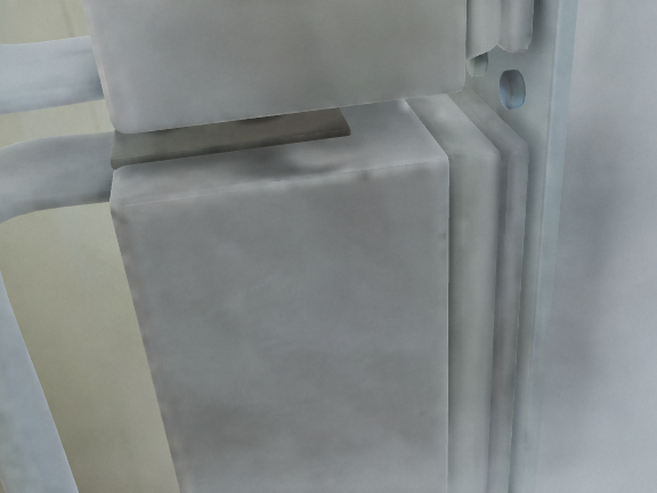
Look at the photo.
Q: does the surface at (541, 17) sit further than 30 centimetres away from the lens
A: no
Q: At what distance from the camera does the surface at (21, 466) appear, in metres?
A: 0.201 metres
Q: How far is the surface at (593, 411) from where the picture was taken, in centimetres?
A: 20.7 centimetres
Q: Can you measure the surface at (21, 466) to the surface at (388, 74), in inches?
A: 5.3 inches
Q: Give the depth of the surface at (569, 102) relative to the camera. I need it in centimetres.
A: 16.0 centimetres
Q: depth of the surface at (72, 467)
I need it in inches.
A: 45.4 inches
